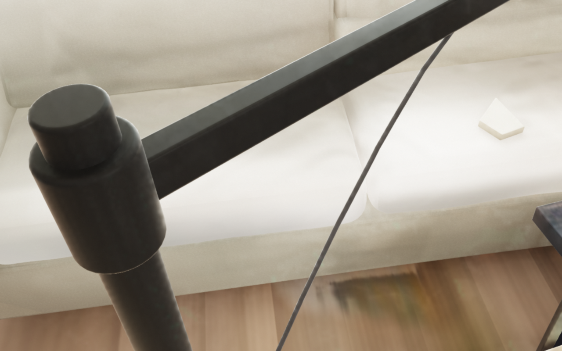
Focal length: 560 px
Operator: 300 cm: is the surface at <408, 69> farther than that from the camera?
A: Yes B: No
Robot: B
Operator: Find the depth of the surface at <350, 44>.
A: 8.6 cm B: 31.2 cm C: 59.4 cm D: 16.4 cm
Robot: B
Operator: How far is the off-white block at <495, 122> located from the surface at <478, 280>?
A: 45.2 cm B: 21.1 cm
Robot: A
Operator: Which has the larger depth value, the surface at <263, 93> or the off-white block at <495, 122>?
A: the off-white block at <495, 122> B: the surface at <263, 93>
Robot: A
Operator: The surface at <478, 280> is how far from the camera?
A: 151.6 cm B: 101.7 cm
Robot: A
